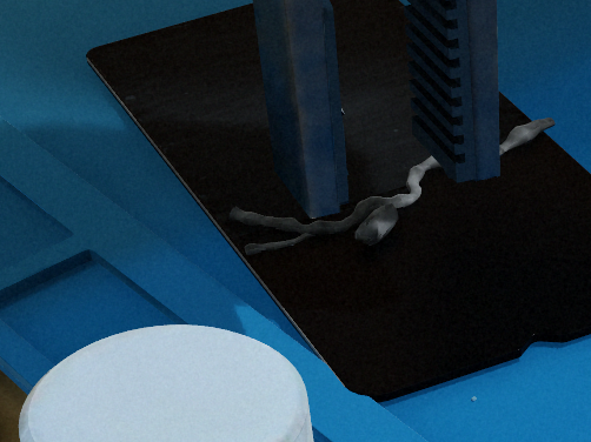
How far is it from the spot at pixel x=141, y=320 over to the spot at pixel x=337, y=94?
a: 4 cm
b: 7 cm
b
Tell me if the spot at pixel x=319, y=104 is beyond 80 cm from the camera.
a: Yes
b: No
b
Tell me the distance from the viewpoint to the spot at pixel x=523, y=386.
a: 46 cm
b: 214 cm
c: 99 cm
a
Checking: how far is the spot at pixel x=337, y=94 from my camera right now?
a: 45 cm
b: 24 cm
a
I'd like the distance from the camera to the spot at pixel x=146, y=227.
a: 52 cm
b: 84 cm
a
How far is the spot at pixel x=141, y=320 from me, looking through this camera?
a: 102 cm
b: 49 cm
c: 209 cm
b
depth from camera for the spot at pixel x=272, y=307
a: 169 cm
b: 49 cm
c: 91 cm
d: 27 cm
b
